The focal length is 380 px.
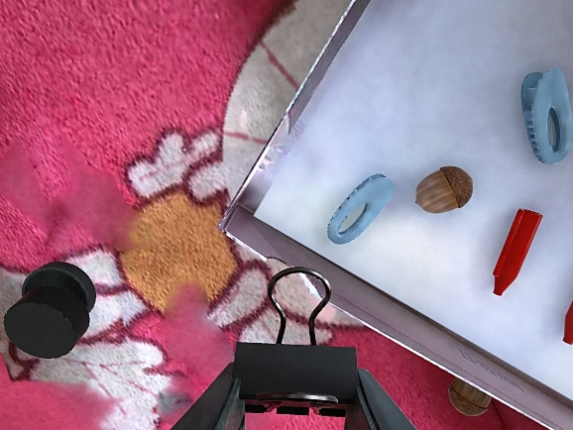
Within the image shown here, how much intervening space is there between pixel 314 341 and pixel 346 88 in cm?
10.7

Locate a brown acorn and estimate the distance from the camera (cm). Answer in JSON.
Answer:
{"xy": [444, 192], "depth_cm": 15.0}

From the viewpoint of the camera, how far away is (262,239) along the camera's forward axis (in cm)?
15.8

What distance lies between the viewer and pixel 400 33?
152 millimetres

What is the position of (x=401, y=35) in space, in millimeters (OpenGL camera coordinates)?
(46, 71, -152)

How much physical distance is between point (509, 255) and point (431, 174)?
5.2 centimetres

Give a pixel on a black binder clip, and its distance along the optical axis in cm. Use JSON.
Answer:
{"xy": [336, 379], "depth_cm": 8.6}

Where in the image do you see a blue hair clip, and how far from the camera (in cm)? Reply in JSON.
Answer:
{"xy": [380, 188], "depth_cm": 15.5}

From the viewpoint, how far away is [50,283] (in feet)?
0.604

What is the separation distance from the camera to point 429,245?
173 millimetres

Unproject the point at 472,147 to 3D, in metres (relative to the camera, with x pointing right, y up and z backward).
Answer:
(0.079, 0.029, -0.162)

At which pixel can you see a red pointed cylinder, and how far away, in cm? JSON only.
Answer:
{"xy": [526, 224], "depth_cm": 16.0}

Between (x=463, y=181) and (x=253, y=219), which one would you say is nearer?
(x=463, y=181)

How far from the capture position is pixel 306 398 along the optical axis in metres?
0.064

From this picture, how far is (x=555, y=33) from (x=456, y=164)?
0.202 feet

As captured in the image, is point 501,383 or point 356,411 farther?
point 501,383

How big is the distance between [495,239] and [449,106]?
6.4cm

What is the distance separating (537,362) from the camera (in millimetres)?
186

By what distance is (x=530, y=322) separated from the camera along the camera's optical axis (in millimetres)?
181

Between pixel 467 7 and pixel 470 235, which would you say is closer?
pixel 467 7

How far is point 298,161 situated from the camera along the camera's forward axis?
6.53 inches
